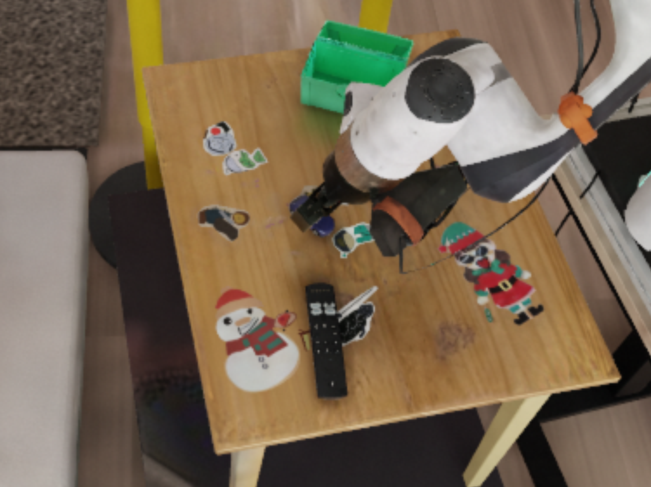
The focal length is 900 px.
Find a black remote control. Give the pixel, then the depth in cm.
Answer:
[328, 318], 111.6 cm

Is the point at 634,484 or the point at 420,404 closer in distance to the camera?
the point at 420,404

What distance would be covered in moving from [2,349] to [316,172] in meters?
0.736

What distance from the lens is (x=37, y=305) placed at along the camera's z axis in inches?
65.48

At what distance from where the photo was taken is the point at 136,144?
2401mm

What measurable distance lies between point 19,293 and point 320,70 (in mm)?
747

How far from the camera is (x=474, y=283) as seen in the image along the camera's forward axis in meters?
1.185

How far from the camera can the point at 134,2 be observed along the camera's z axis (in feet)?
5.286

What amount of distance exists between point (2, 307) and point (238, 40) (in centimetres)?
128.5

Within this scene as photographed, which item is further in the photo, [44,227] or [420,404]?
[44,227]

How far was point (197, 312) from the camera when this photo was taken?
111.4 cm

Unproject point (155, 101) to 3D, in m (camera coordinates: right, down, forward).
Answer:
(-0.248, -0.208, 1.291)

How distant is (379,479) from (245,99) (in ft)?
2.272

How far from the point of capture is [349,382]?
109.0 centimetres

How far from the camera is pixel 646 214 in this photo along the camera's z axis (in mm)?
1423

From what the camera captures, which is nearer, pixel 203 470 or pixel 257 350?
pixel 257 350

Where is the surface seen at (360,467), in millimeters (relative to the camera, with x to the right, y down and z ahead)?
(58, 384, 1566)

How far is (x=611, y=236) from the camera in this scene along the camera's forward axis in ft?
4.918
